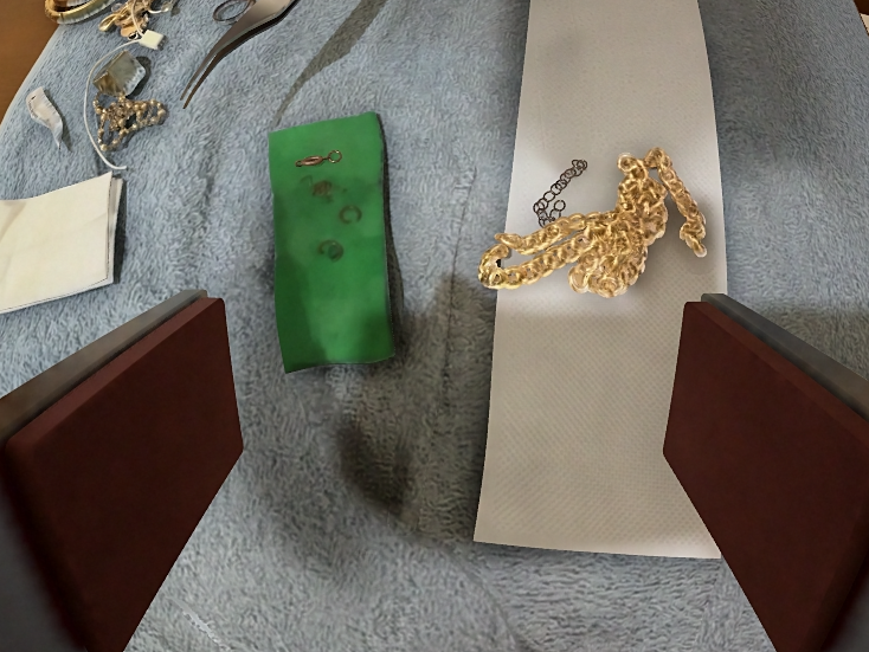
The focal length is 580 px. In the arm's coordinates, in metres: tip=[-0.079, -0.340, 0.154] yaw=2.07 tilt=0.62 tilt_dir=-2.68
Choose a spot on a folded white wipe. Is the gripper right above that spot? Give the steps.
Folded white wipe: at (32, 255)
Going straight down, the gripper lands at: (444, 442)
Error right in the image: about -0.146 m
Error up in the image: about 0.054 m
Image right, in the arm's axes = (cos(yaw), sin(yaw)) = (cos(2.07), sin(2.07)) = (-0.479, 0.878)
Image up, in the arm's axes = (-sin(yaw), cos(yaw)) = (-0.878, -0.479)
Move = error right * image right + error up * image up = -0.146 * (-0.479, 0.878) + 0.054 * (-0.878, -0.479) = (0.023, -0.154) m
Goal = tip + move = (-0.079, -0.340) + (0.023, -0.154) = (-0.056, -0.494) m
Distance to move = sqrt(0.023^2 + (-0.154)^2) = 0.156 m
Lined up (within 0.02 m)? 0.156 >= 0.02, so no
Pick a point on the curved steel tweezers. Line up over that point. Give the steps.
Curved steel tweezers: at (269, 17)
Going straight down, the gripper lands at: (444, 442)
Error right in the image: about -0.058 m
Error up in the image: about 0.122 m
Image right, in the arm's axes = (cos(yaw), sin(yaw)) = (cos(2.07), sin(2.07)) = (-0.479, 0.878)
Image up, in the arm's axes = (-sin(yaw), cos(yaw)) = (-0.878, -0.479)
Move = error right * image right + error up * image up = -0.058 * (-0.479, 0.878) + 0.122 * (-0.878, -0.479) = (-0.079, -0.109) m
Goal = tip + move = (-0.079, -0.340) + (-0.079, -0.109) = (-0.158, -0.449) m
Distance to move = sqrt((-0.079)^2 + (-0.109)^2) = 0.135 m
Lined up before the move (within 0.02 m)? 0.135 >= 0.02, so no
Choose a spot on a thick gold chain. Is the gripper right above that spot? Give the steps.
Thick gold chain: at (630, 217)
Going straight down, the gripper lands at: (444, 442)
Error right in the image: about 0.056 m
Error up in the image: about 0.067 m
Image right, in the arm's axes = (cos(yaw), sin(yaw)) = (cos(2.07), sin(2.07)) = (-0.479, 0.878)
Image up, in the arm's axes = (-sin(yaw), cos(yaw)) = (-0.878, -0.479)
Move = error right * image right + error up * image up = 0.056 * (-0.479, 0.878) + 0.067 * (-0.878, -0.479) = (-0.086, 0.017) m
Goal = tip + move = (-0.079, -0.340) + (-0.086, 0.017) = (-0.165, -0.323) m
Distance to move = sqrt((-0.086)^2 + 0.017^2) = 0.088 m
Lined up (within 0.02 m)? 0.088 >= 0.02, so no
